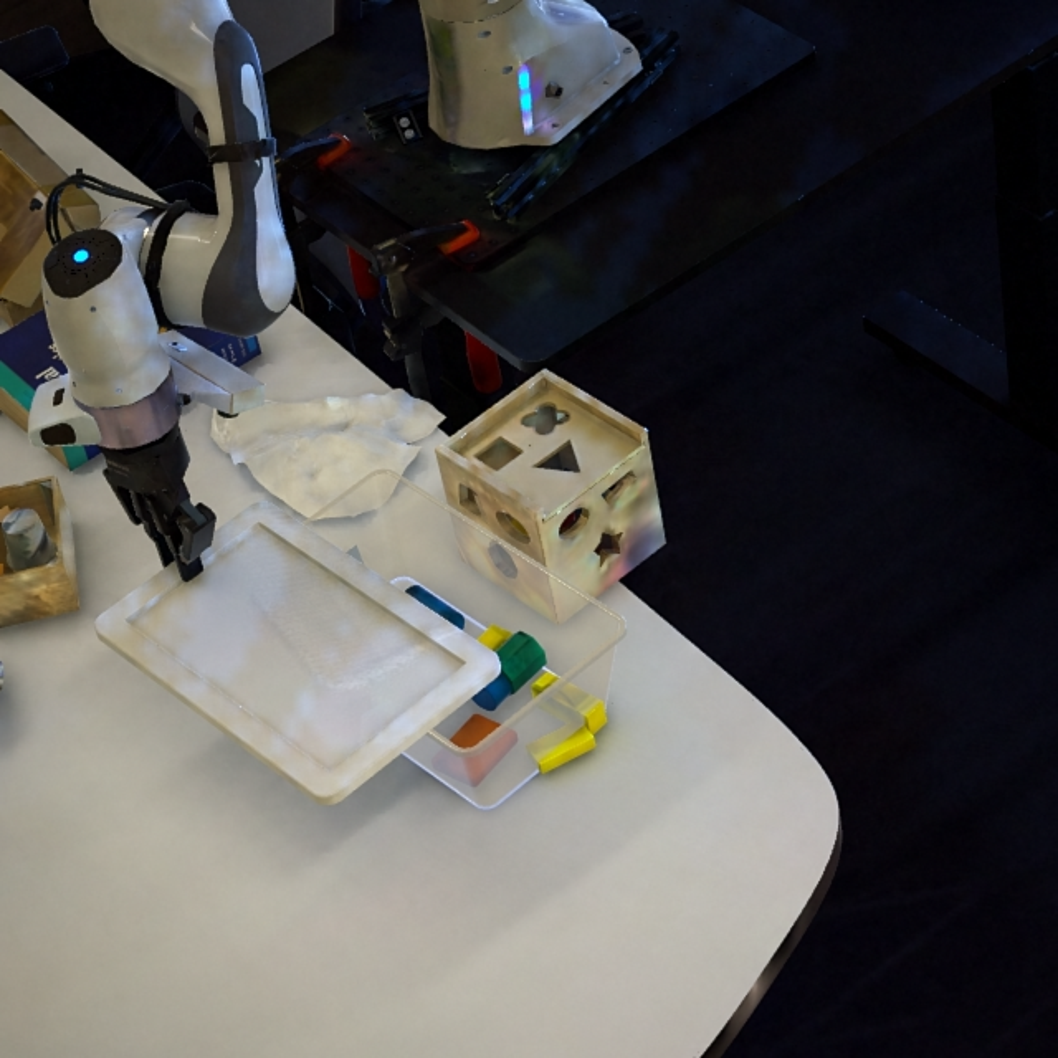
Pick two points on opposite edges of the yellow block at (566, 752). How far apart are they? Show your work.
Actual size ≈ 5.6 cm
Opposite edges: (540, 772), (591, 734)
Size in the image = √((591 − 540)² + (772 − 734)²) = 64 px
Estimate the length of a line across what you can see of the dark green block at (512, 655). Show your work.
Actual size ≈ 4.0 cm
Opposite edges: (501, 644), (532, 677)
Size in the image = √((532 − 501)² + (677 − 644)²) = 45 px
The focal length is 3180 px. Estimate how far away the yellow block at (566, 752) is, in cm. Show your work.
Depth = focal length × actual size ÷ size in the image = 3180 × 5.6 ÷ 64 = 278.2 cm
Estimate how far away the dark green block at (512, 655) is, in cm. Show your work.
Depth = focal length × actual size ÷ size in the image = 3180 × 4.0 ÷ 45 = 282.7 cm
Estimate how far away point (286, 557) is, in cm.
285.6
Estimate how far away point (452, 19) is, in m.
3.06
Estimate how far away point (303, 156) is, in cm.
321.0
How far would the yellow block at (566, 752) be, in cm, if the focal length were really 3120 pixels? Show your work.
Depth = focal length × actual size ÷ size in the image = 3120 × 5.6 ÷ 64 = 273.0 cm
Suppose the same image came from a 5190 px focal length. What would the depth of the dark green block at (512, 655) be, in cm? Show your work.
Depth = focal length × actual size ÷ size in the image = 5190 × 4.0 ÷ 45 = 461.3 cm
